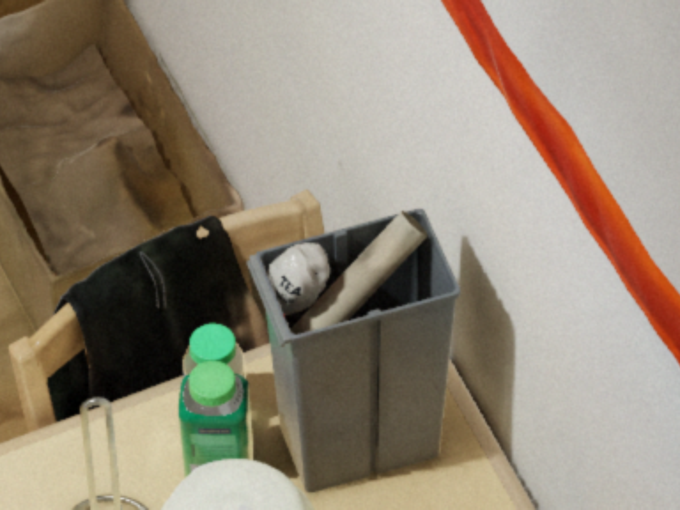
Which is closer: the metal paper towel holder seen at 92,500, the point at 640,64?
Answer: The point at 640,64.
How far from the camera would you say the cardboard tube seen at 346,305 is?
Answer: About 4.48 meters.
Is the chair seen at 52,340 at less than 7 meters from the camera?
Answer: Yes.
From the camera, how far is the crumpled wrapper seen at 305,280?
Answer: About 4.42 meters.
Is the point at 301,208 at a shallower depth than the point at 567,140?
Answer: No.
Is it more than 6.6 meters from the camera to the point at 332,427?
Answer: No.
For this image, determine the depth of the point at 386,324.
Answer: About 4.42 meters.
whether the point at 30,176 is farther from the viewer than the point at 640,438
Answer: Yes.
